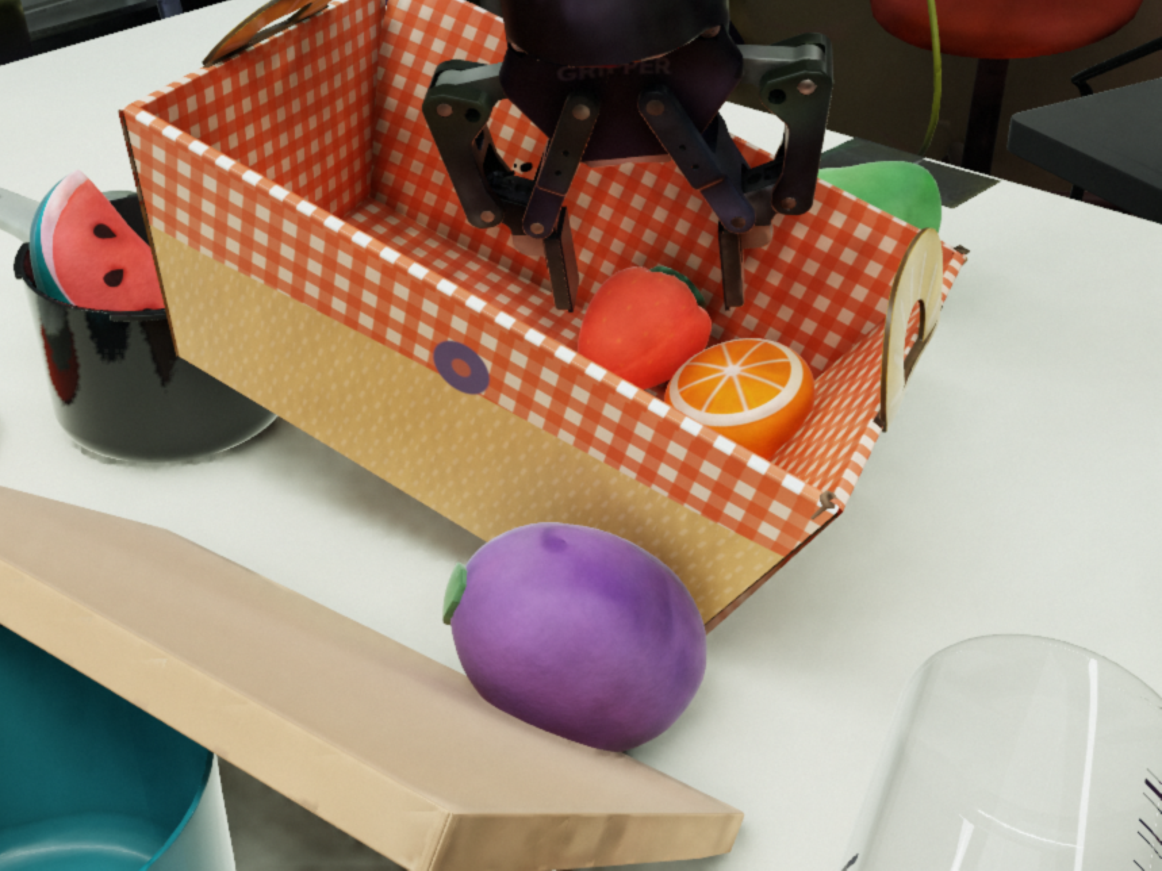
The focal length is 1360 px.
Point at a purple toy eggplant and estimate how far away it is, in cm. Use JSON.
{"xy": [618, 641], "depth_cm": 38.6}
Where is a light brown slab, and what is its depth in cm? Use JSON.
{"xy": [346, 759], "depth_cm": 26.1}
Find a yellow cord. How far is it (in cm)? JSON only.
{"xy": [936, 62], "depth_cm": 155.4}
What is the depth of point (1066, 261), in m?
0.683
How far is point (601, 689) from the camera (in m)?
0.386
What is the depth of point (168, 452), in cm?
57.5
